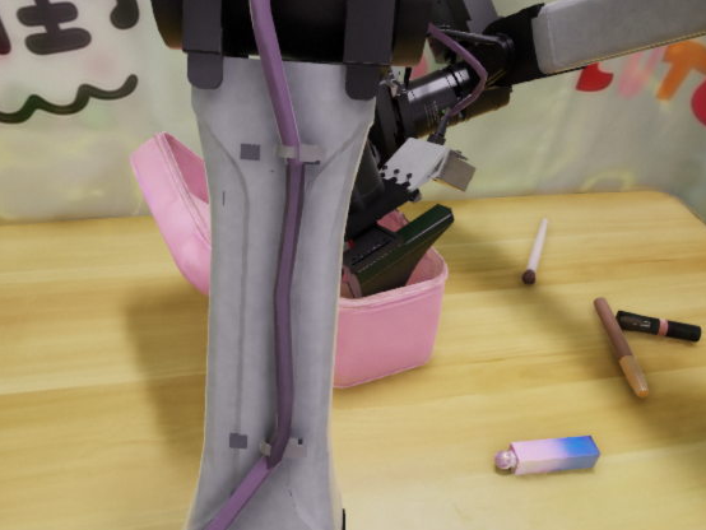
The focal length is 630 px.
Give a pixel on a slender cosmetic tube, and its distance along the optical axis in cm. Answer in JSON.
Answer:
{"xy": [618, 336], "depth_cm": 61.8}

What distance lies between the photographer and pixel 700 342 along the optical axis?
0.642 meters

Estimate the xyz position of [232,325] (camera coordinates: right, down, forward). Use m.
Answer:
(-0.043, 0.021, 0.222)

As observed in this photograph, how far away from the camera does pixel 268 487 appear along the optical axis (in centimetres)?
23.2

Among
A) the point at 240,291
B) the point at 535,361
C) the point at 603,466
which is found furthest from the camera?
the point at 535,361

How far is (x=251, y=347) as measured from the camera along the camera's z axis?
22.2 centimetres

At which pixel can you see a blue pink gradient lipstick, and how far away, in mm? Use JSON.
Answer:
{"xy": [519, 463], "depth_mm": 487}

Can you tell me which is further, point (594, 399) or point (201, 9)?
point (594, 399)

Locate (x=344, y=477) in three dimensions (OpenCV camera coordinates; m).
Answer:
(-0.006, 0.163, 0.483)

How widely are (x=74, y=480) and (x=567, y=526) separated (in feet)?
1.198

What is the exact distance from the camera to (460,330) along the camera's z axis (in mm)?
628

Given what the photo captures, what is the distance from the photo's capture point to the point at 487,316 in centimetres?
64.9

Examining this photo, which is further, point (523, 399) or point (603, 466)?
point (523, 399)

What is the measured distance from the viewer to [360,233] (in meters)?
0.520

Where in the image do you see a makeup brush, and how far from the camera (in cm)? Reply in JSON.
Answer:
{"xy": [530, 272], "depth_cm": 69.3}

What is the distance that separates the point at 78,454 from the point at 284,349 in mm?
348

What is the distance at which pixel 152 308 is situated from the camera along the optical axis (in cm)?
61.9

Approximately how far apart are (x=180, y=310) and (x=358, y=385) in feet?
0.643

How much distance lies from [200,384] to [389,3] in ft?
1.378

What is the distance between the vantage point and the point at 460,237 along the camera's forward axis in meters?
0.762
